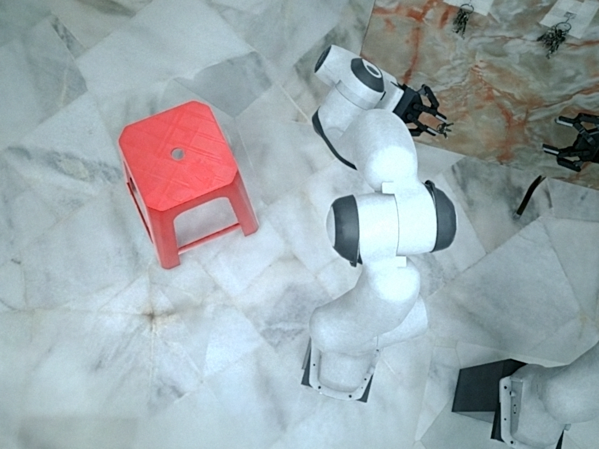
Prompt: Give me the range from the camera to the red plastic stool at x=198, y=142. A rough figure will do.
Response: Around 1.8 meters

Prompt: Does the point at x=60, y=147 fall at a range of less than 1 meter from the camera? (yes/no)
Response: No

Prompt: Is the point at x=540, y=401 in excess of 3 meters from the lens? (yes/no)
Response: No

